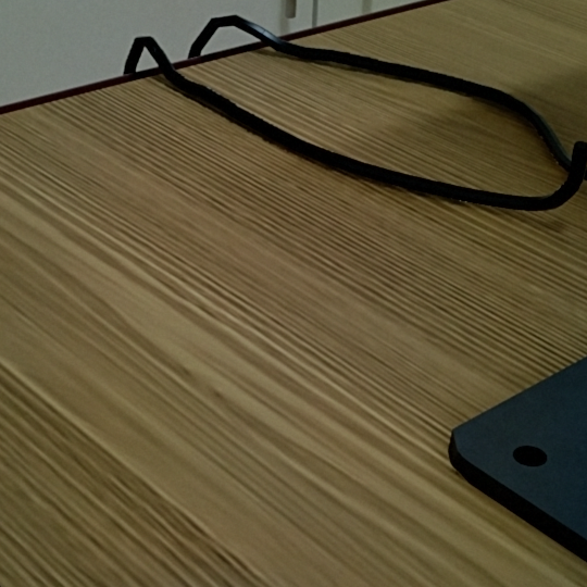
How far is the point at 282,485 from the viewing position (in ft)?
0.83

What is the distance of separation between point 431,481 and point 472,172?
0.13 meters

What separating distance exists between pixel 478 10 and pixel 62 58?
730mm

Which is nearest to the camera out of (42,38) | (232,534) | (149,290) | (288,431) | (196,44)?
(232,534)

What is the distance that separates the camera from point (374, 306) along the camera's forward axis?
30.9cm

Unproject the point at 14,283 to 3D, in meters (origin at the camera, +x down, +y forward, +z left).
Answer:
(-0.002, 0.312, 0.060)

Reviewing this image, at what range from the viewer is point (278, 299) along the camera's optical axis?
12.19 inches

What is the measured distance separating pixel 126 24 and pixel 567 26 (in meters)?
0.77

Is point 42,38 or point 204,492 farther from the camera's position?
point 42,38

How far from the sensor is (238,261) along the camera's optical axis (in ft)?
1.06

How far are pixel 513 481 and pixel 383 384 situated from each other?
0.04 metres

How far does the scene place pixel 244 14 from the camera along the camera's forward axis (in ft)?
4.15

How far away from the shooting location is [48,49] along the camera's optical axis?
1144 mm

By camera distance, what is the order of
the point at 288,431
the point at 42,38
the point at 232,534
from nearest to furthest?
1. the point at 232,534
2. the point at 288,431
3. the point at 42,38

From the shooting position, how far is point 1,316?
0.30 meters

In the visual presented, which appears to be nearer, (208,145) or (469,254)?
(469,254)

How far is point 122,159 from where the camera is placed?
0.37 meters

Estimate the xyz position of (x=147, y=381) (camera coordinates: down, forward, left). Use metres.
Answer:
(0.017, 0.281, 0.028)

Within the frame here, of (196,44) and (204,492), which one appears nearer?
(204,492)

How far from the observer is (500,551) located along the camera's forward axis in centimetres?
24.1

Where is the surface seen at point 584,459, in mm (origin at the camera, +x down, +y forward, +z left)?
(30, 257, -52)

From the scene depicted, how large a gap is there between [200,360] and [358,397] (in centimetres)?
3.3

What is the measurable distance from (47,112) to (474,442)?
0.18 meters
